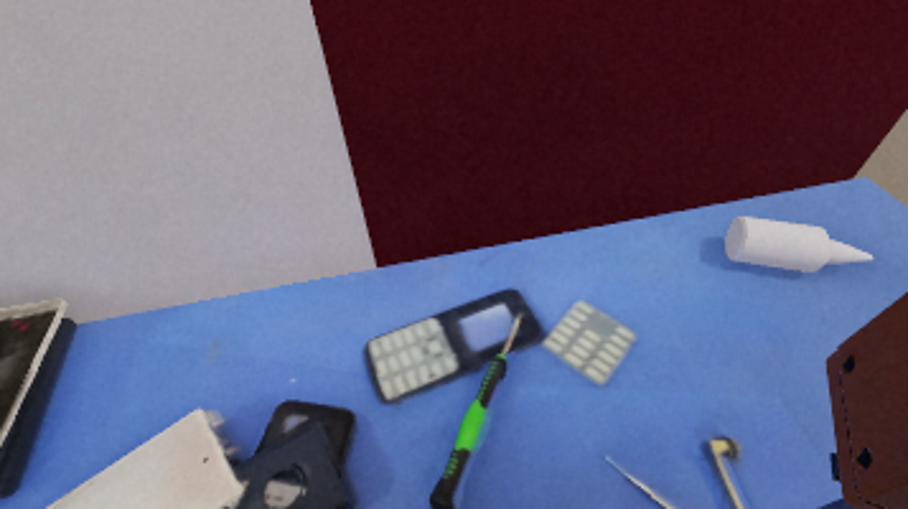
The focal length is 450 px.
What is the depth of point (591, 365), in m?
0.29
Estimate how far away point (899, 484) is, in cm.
9.8
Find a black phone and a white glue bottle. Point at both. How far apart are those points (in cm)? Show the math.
Black phone: at (408, 355), depth ≈ 29.3 cm
White glue bottle: at (756, 232), depth ≈ 32.4 cm
Gap across the image ≈ 25.9 cm
Depth gap = 32.4 − 29.3 = 3.1 cm
Straight-line distance = √(gap across the image² + depth gap²) = √(25.9² + 3.1²) = 26.1 cm
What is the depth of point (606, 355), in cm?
29.3
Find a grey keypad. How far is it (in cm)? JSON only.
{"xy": [604, 339], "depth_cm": 30.1}
